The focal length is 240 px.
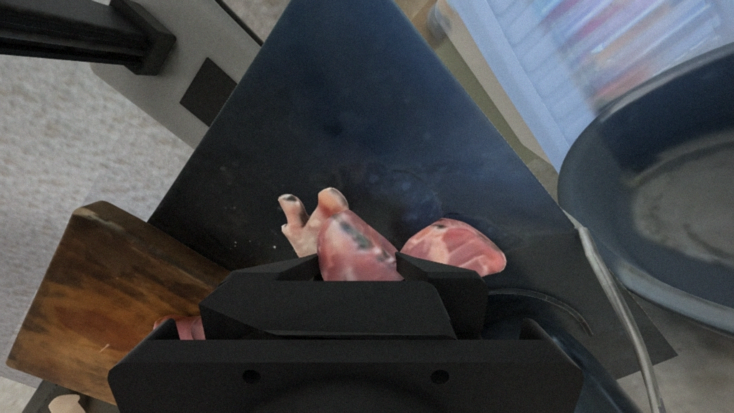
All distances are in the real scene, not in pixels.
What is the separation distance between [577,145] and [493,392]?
574 millimetres

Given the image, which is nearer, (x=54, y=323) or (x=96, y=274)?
(x=96, y=274)

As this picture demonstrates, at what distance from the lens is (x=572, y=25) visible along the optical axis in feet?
1.36

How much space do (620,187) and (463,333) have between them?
2.099 ft

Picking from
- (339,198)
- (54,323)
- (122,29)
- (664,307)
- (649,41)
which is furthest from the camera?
(122,29)

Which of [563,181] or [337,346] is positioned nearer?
[337,346]

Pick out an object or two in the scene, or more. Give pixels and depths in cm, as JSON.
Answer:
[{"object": "long thin cable", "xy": [657, 398], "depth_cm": 13.2}]

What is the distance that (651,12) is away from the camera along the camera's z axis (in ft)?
1.34

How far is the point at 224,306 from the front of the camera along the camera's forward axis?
6.7 centimetres

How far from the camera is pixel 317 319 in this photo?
64 millimetres

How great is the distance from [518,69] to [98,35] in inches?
36.76

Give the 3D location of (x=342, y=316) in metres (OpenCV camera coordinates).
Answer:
(-0.006, 0.030, 0.064)

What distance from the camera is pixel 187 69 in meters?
0.81

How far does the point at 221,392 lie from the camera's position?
0.171ft

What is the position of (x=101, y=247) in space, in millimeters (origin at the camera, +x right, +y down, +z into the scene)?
(-246, 37, 221)

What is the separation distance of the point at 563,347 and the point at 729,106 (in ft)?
1.84

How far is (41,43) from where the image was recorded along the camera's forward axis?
1.646ft

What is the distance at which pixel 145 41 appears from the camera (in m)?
0.68
